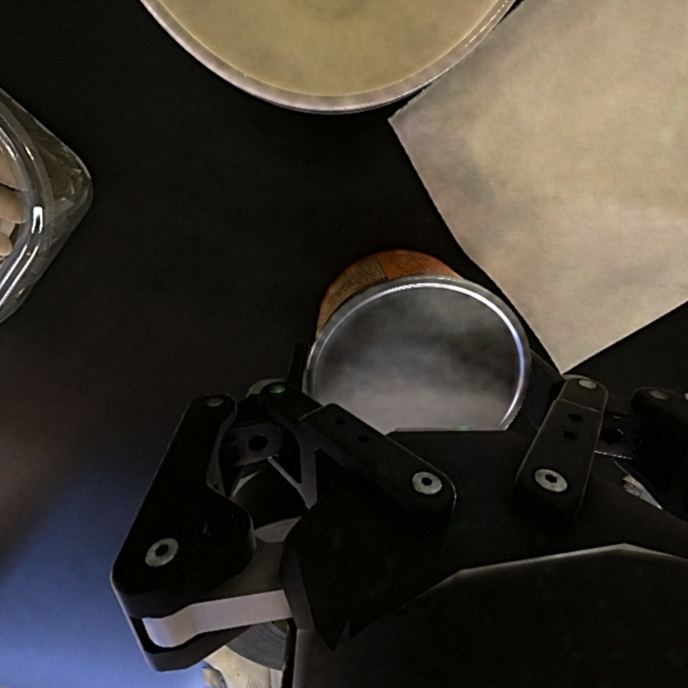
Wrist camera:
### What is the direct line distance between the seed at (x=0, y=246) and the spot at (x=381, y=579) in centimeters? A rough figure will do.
about 16 cm

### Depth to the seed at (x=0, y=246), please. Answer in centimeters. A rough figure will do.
about 12 cm

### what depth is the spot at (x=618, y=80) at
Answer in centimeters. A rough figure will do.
about 14 cm

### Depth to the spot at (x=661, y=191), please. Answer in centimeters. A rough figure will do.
about 15 cm

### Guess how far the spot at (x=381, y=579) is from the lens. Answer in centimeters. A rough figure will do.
about 6 cm

